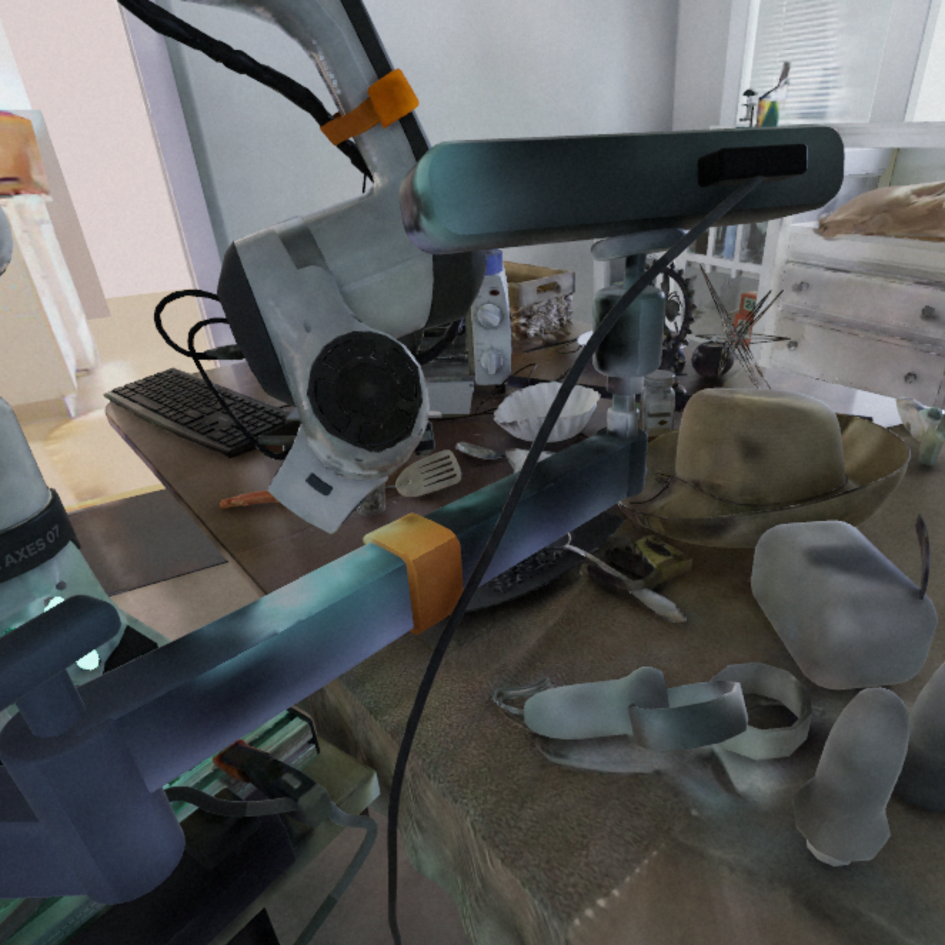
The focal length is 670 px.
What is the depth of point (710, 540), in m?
0.674
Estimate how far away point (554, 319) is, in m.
1.537
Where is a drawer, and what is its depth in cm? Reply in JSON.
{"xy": [925, 297], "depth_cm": 196.1}
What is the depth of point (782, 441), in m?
0.685
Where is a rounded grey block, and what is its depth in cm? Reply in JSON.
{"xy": [860, 597], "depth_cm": 51.3}
